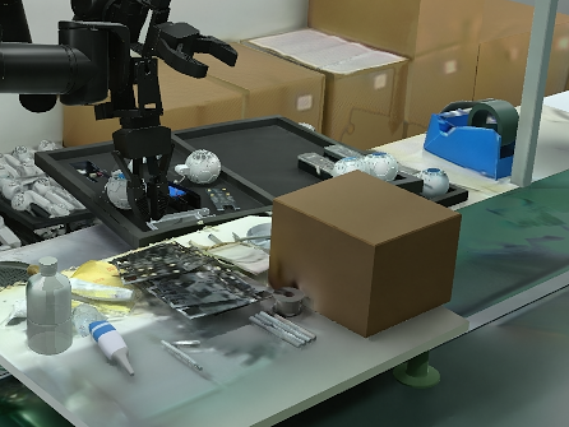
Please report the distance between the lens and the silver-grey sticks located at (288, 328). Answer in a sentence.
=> The camera's distance to the silver-grey sticks located at (288, 328) comes out to 1.59 metres.
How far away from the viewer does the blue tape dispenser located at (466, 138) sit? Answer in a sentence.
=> The scene depth at the blue tape dispenser located at (466, 138) is 2.45 metres.
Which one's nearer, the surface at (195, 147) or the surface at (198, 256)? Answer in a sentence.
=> The surface at (195, 147) and the surface at (198, 256) differ in depth, and the closer of them is the surface at (198, 256).
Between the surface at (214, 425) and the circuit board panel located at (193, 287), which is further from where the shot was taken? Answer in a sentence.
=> Of the circuit board panel located at (193, 287) and the surface at (214, 425), the one sitting further away is the circuit board panel located at (193, 287).
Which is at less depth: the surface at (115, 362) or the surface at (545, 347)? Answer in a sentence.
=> Of the two, the surface at (115, 362) and the surface at (545, 347), the one nearest the camera is the surface at (115, 362).
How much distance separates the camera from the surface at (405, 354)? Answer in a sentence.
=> The surface at (405, 354) appears at a camera distance of 1.57 metres.
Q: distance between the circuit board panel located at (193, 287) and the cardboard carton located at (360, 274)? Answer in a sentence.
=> The vector from the circuit board panel located at (193, 287) to the cardboard carton located at (360, 274) has a length of 0.24 metres.
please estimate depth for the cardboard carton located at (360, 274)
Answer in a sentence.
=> The cardboard carton located at (360, 274) is at a depth of 1.57 metres.
